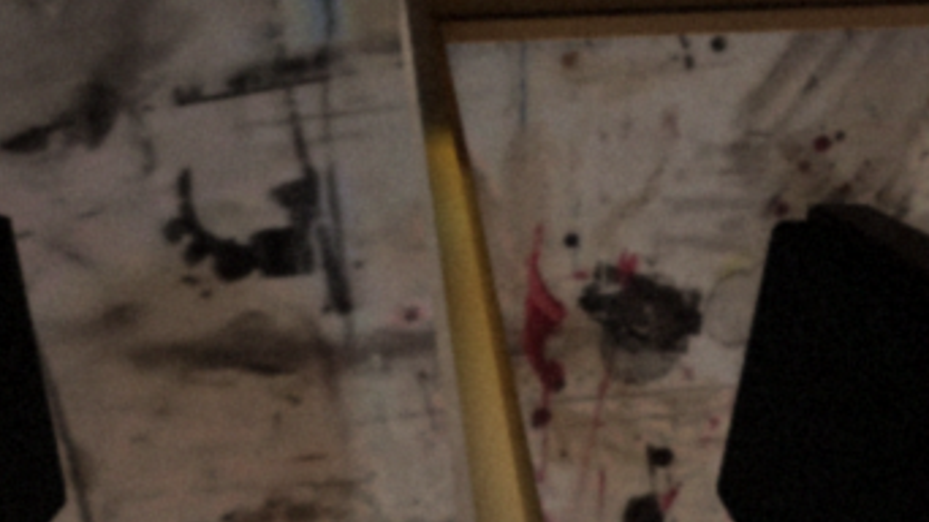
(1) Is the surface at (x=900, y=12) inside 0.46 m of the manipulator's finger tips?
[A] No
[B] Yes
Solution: B
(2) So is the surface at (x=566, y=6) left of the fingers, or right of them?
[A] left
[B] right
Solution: B
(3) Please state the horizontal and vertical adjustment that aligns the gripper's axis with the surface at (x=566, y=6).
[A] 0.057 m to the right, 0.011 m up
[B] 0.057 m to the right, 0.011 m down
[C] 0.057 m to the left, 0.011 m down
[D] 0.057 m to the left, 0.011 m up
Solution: A
